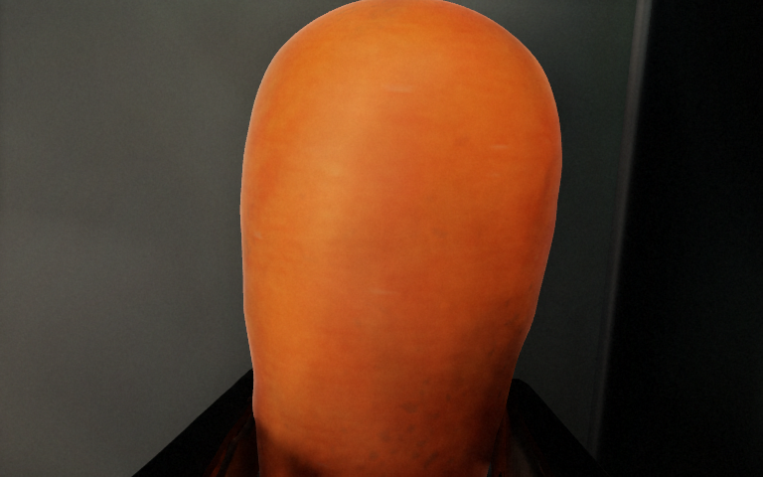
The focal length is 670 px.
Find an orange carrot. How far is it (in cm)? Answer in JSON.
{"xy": [385, 125], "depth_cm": 6.2}
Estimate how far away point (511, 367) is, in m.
0.078
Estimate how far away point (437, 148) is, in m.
0.062
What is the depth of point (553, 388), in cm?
12.8
